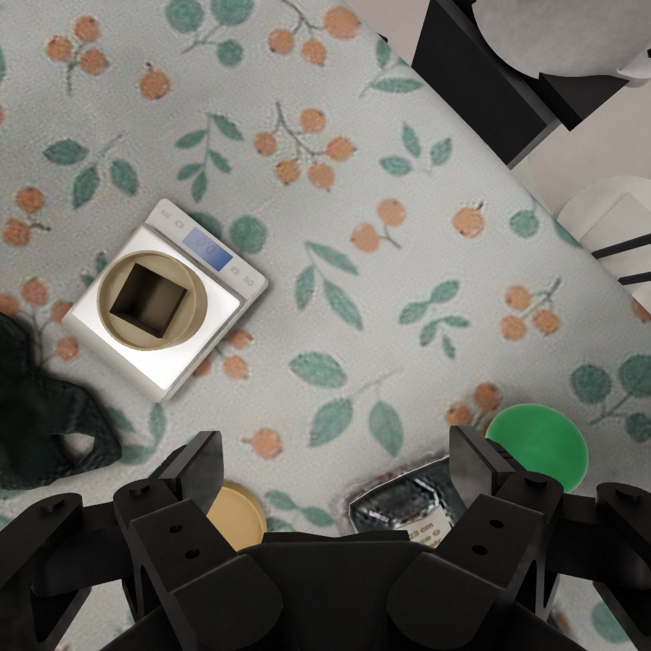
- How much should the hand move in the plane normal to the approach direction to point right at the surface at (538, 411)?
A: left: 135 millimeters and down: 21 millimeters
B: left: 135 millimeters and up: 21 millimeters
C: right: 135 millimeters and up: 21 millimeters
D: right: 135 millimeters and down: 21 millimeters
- D
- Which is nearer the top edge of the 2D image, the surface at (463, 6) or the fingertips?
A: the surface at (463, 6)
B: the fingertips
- A
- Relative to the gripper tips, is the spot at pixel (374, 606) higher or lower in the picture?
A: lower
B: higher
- A
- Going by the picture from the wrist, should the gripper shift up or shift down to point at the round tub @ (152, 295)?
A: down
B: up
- B
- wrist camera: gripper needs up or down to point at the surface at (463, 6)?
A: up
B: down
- A
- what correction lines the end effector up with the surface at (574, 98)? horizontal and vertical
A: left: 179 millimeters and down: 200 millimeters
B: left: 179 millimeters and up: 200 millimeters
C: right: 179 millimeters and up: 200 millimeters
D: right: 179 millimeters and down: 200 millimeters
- C
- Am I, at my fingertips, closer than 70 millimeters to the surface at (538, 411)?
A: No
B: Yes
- A
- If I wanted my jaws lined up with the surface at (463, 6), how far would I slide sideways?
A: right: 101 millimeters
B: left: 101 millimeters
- A
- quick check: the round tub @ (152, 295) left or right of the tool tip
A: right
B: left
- B
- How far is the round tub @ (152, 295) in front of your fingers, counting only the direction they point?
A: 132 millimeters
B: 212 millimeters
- A
